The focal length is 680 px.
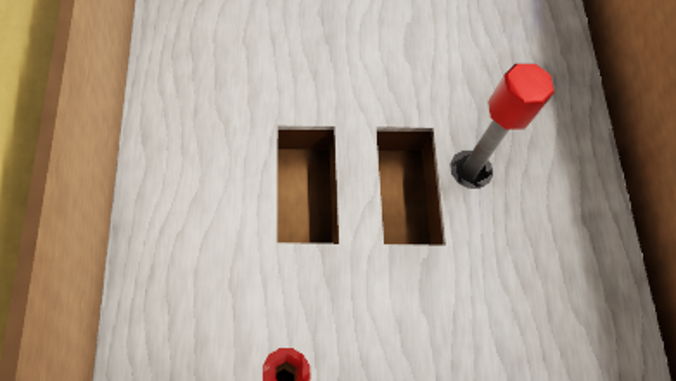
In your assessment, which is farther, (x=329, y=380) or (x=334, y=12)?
(x=334, y=12)

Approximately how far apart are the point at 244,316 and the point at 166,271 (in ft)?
0.07

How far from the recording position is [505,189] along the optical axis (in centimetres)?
16.5

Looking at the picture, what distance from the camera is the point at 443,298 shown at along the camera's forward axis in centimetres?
15.3

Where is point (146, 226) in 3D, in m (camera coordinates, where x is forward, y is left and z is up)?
(0.151, 0.043, -0.008)

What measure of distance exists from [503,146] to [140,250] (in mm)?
89

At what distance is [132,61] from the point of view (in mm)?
168

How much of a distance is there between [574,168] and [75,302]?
117 millimetres

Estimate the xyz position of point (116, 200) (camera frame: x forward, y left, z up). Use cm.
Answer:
(15.3, 5.1, -0.2)

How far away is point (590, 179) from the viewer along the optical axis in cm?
16.8

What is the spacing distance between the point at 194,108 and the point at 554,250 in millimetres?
90

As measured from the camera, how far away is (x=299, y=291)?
14.9 cm

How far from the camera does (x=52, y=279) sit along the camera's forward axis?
0.364ft

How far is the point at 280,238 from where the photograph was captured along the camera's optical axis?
167mm

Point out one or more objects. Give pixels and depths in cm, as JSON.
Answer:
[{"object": "red-headed peg", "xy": [526, 101], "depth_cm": 12.9}]

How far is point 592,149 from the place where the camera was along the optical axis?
0.17 m

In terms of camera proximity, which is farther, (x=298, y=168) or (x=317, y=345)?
(x=298, y=168)

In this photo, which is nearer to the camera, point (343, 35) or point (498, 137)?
point (498, 137)
